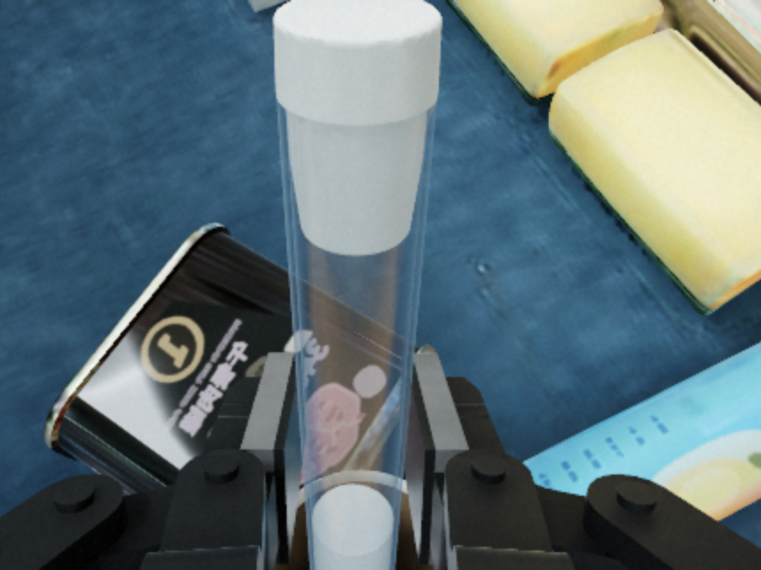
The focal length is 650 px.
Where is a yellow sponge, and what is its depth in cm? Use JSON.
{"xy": [625, 130], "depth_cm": 26.2}
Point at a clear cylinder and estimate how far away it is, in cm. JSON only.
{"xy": [367, 186], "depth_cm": 8.1}
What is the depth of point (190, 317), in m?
0.216
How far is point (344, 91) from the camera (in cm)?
7.3
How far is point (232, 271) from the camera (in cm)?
22.3
